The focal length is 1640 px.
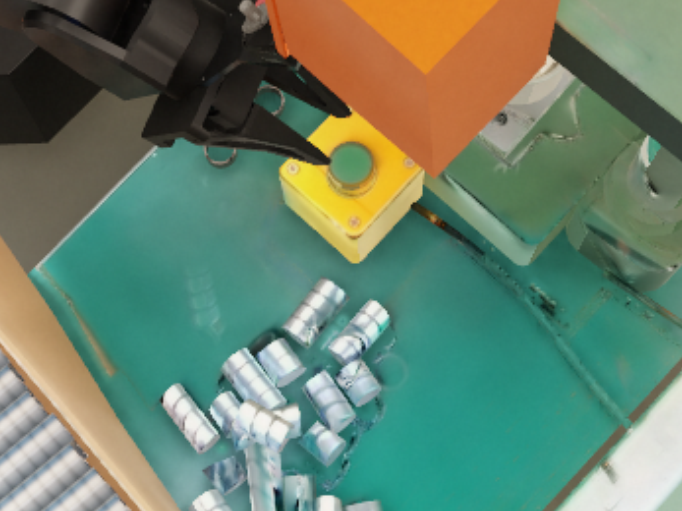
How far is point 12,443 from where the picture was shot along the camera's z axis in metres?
0.991

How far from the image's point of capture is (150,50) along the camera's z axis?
0.884 metres

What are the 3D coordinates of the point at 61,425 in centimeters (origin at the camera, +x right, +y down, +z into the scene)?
(-17.0, 10.3, 98.6)

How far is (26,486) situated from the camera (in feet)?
3.207

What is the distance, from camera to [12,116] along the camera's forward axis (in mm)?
1749

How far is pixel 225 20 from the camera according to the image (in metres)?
0.916

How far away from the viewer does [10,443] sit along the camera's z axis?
0.989 metres

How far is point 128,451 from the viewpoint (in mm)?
979

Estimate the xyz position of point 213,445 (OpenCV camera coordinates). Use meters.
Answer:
(-0.080, 0.120, 1.025)

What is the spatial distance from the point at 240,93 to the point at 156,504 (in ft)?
0.777

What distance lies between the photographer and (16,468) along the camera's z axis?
98.0 centimetres

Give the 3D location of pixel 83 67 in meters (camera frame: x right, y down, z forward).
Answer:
(-0.143, -0.104, 0.906)

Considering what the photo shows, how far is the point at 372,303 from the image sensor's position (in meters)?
1.028
